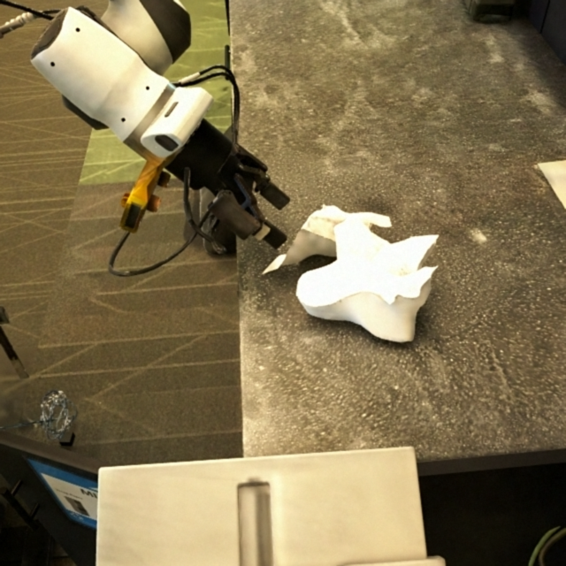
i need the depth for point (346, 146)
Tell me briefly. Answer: The distance from the camera to point (346, 146) is 1005 millimeters.
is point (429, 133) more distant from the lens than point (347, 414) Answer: yes
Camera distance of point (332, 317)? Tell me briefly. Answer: From where the picture was taken, point (332, 317) is about 736 millimeters away.
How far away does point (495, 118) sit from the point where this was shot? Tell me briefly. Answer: The estimated depth of point (495, 118) from the camera is 1042 millimeters.
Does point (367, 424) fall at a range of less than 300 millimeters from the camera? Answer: no
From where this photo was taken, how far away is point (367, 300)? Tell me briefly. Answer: The distance between the lens and point (367, 300) is 699 millimeters.
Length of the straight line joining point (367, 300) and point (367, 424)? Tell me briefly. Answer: distance from point (367, 300) to point (367, 424) is roughly 138 millimeters
